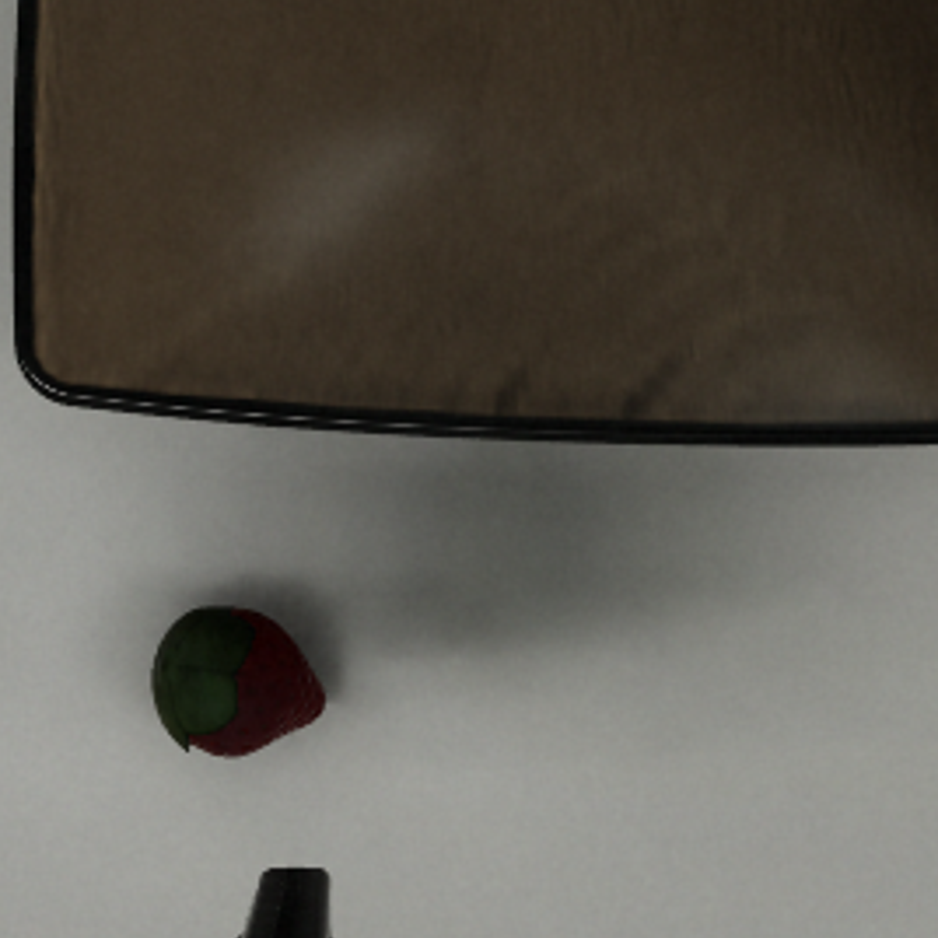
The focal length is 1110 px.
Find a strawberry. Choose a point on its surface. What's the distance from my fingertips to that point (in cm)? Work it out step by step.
Where the fingertips would meet: pixel (298, 927), depth ≈ 16.2 cm
Strawberry: pixel (229, 684), depth ≈ 21.4 cm
Forward = object depth - fingertip depth = 21.4 - 16.2 = 5.2 cm
Right of the fingertips ≈ -1.6 cm
Down from the fingertips ≈ -2.8 cm
Straight-line distance = √(forward² + right² + down²) = √(5.2² + (-1.6)² + (-2.8)²) = 6.1 cm
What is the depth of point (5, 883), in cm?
25.3
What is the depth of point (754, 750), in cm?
24.9
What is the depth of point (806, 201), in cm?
19.8
